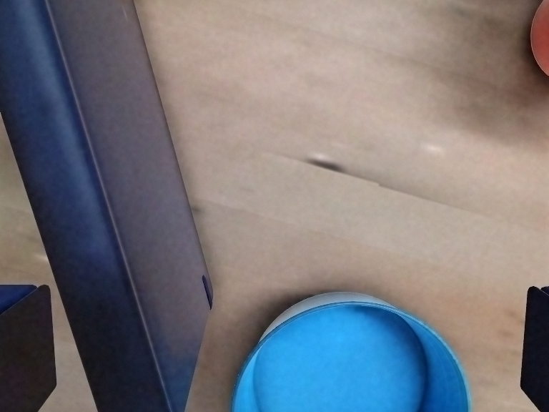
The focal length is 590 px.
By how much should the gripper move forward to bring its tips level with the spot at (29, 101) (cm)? 6.7 centimeters.
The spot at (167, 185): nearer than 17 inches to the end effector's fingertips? Yes.
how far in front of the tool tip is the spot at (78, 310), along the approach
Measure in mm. 68 millimeters.
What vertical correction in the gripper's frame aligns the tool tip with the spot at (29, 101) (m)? Up 0.040 meters.
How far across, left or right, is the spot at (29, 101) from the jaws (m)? Left 0.069 meters.
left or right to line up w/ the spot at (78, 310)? Left.
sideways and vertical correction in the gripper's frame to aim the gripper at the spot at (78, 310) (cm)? Left 6.0 centimeters and down 2.0 centimeters.
